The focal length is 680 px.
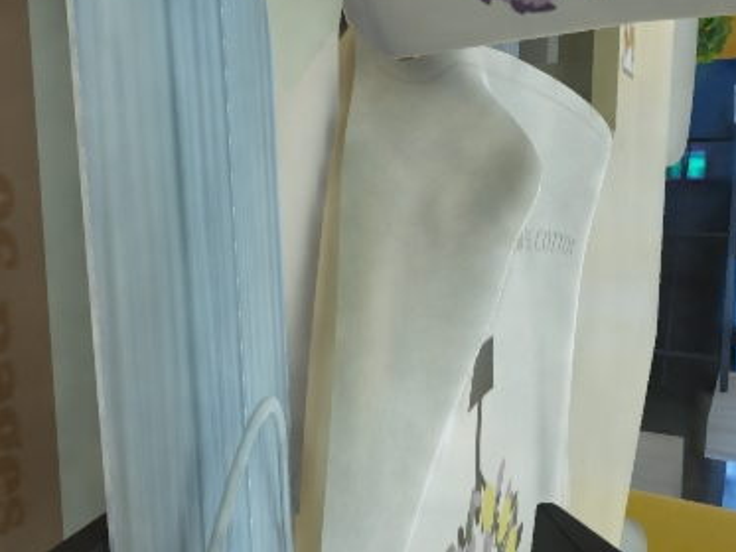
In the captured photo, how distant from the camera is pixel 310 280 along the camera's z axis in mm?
194

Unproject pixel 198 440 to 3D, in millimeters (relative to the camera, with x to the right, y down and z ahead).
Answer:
(-30, 29, 119)

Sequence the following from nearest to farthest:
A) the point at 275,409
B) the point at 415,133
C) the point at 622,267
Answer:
the point at 275,409 < the point at 415,133 < the point at 622,267

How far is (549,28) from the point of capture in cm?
19.4

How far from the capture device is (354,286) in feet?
0.62

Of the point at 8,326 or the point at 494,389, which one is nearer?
the point at 8,326

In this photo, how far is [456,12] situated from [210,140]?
10.3 cm

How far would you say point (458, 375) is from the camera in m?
0.24

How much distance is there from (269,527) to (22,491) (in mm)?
68

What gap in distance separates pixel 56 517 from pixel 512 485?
1.092ft

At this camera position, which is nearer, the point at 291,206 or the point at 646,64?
the point at 291,206

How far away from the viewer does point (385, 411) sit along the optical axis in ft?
0.68

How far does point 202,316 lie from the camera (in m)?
0.12

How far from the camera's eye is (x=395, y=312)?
211 mm

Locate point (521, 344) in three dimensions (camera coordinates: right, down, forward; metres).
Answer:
(0.091, 0.040, 0.407)

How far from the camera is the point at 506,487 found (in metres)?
0.40

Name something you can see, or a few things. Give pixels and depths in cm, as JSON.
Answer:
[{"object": "blue face mask", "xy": [204, 119], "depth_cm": 12.3}]

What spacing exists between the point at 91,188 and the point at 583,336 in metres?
0.59
